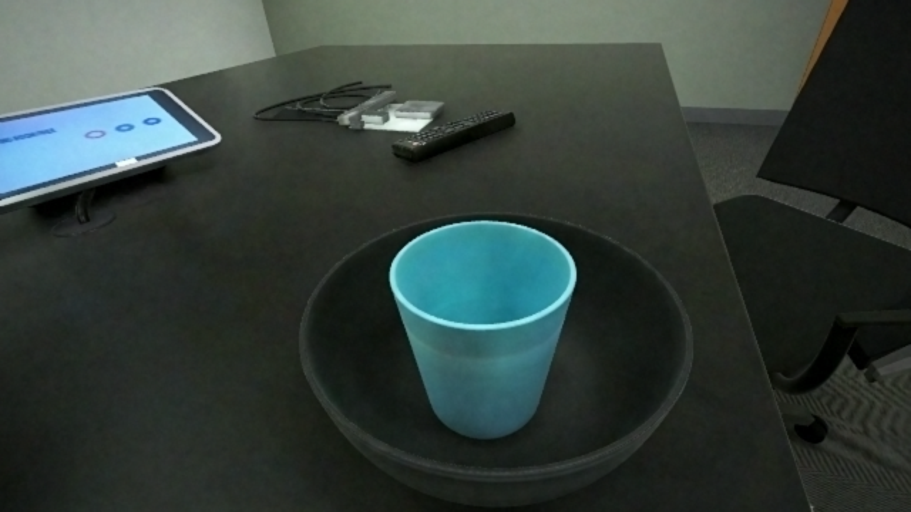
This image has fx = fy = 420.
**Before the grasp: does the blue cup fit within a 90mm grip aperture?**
yes

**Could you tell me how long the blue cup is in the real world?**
98mm

